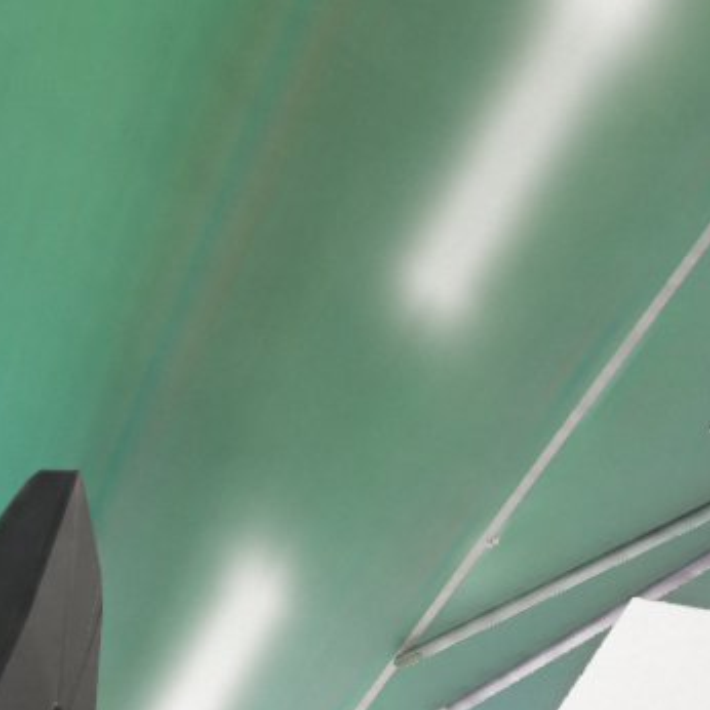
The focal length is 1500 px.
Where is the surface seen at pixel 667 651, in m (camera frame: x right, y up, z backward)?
(0.060, -0.057, -0.288)

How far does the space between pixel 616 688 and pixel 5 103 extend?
0.167 m

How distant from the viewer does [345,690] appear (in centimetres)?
31.6

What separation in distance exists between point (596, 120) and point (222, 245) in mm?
61

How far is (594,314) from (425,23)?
0.058 metres

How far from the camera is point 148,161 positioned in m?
0.220

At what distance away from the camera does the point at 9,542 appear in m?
0.090

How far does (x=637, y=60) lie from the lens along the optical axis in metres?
0.199

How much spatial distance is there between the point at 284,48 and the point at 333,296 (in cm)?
4.6

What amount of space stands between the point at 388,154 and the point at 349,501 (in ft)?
0.260

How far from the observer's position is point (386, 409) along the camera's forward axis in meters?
0.253

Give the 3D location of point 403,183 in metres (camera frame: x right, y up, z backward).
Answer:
(0.007, 0.025, -0.218)

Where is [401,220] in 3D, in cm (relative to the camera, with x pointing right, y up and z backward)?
(0.7, 2.0, -22.3)

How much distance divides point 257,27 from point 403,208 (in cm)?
3.6

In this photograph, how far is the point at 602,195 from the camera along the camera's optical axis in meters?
0.216

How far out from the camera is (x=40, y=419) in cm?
26.4

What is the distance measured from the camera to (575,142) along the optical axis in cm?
21.0

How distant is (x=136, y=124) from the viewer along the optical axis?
0.706 ft
